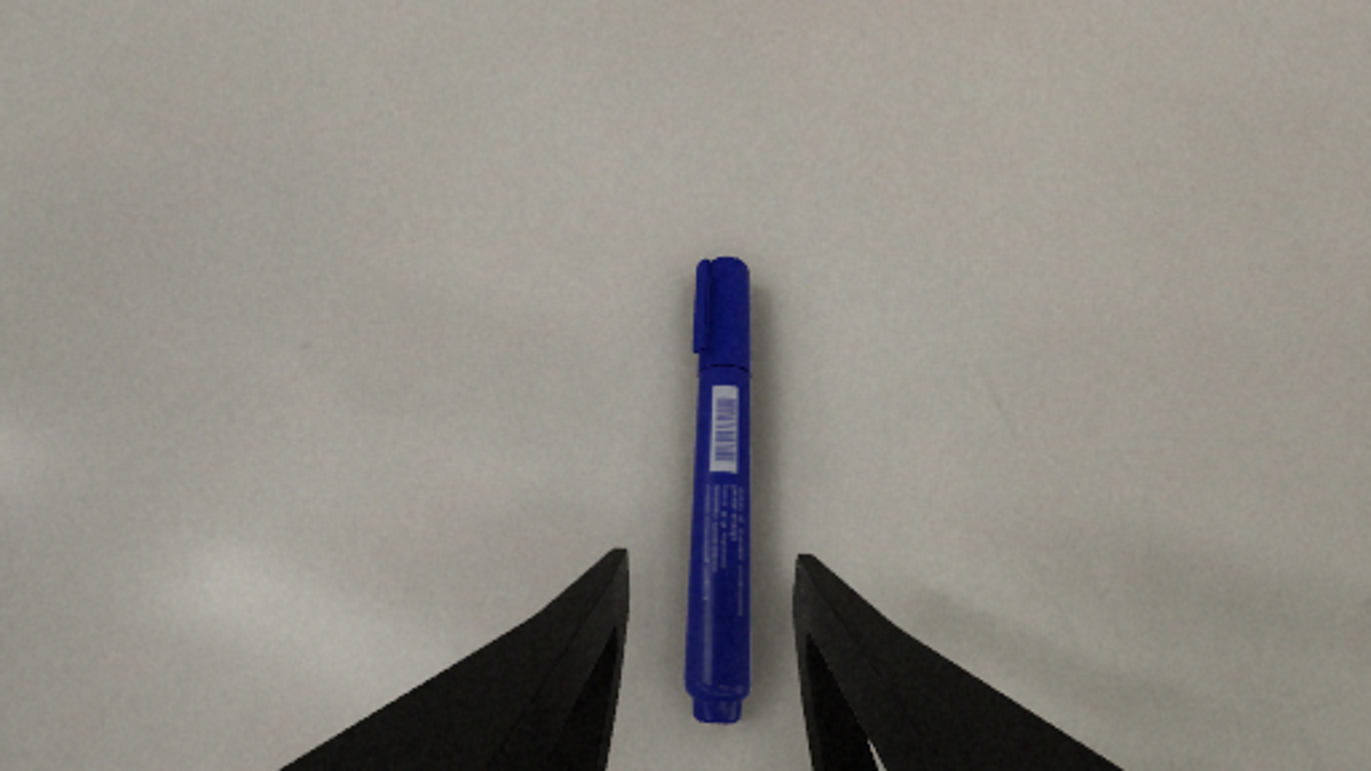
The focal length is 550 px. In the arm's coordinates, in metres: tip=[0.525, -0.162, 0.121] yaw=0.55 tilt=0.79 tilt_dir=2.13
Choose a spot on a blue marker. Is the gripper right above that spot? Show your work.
Blue marker: at (724, 579)
Spot straight below the gripper: (709, 587)
Gap right in the image ~ 0.004 m
Gap up in the image ~ 0.002 m
Image right, in the arm's axes = (cos(yaw), sin(yaw)) = (cos(0.55), sin(0.55)) = (0.853, 0.523)
Image up, in the arm's axes = (-sin(yaw), cos(yaw)) = (-0.523, 0.853)
Move = gap right * image right + gap up * image up = 0.004 * (0.853, 0.523) + 0.002 * (-0.523, 0.853) = (0.002, 0.004) m
Target = tip + move = (0.525, -0.162) + (0.002, 0.004) = (0.527, -0.158) m
Distance to move = sqrt(0.002**2 + 0.004**2) = 0.004 m
Lined up (within 0.02 m)? 0.004 < 0.02, so yes
